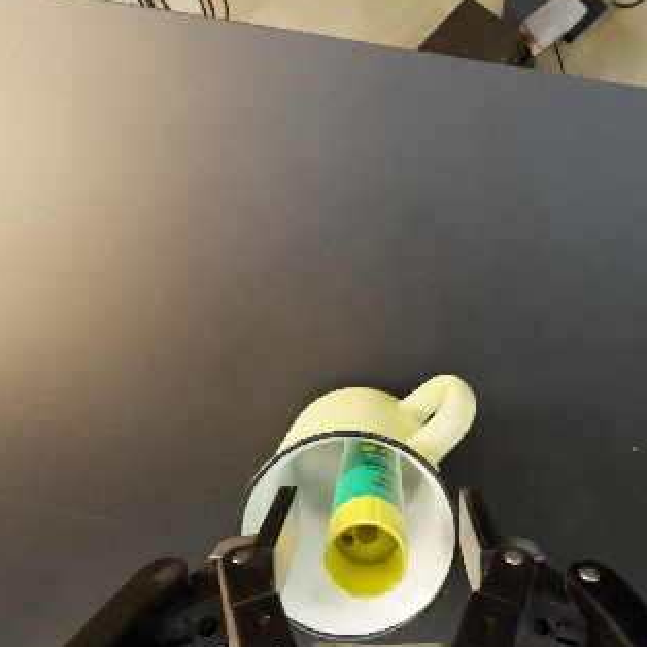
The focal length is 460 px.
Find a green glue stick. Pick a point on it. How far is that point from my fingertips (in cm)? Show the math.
Where the fingertips would meet: at (379, 506), depth ~ 17.7 cm
Green glue stick: at (378, 518), depth ~ 16.1 cm
Forward = object depth - fingertip depth = 16.1 - 17.7 = -1.6 cm
Right of the fingertips ~ 0.0 cm
Down from the fingertips ~ -0.2 cm
Straight-line distance = sqrt(forward**2 + right**2 + down**2) = sqrt((-1.6)**2 + 0.0**2 + (-0.2)**2) = 1.6 cm
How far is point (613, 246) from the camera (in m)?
0.270
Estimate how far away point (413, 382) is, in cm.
27.8
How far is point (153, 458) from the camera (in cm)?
28.2
